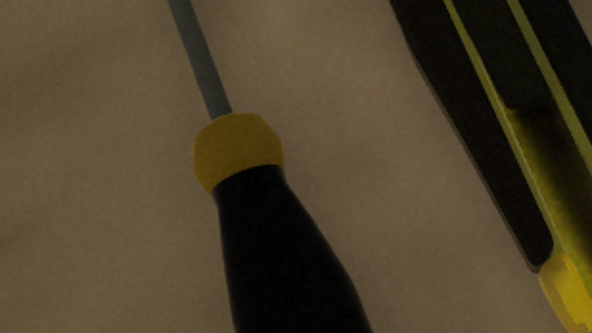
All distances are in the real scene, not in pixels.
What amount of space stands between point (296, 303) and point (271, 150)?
0.123ft

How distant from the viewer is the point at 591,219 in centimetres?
24.5

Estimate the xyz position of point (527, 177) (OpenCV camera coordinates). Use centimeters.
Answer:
(4.9, 0.2, 25.0)

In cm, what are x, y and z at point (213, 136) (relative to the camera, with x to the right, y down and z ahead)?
(-1.8, -0.7, 25.6)

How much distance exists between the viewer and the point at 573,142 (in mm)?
249

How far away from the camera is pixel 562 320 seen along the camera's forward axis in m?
0.242

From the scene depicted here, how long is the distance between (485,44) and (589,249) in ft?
0.158

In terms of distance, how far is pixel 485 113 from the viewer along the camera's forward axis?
250 mm

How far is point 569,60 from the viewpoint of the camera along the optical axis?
249 millimetres

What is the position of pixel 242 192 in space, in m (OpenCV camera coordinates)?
(-0.012, 0.006, 0.252)

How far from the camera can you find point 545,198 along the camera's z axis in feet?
0.812

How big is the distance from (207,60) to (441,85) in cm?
5.5

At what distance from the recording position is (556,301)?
24.2 cm

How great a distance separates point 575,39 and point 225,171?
80 millimetres

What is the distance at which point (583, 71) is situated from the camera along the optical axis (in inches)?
9.77

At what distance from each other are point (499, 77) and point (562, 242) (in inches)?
1.45

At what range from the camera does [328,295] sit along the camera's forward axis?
0.787ft

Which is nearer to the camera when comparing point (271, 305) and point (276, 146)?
point (271, 305)
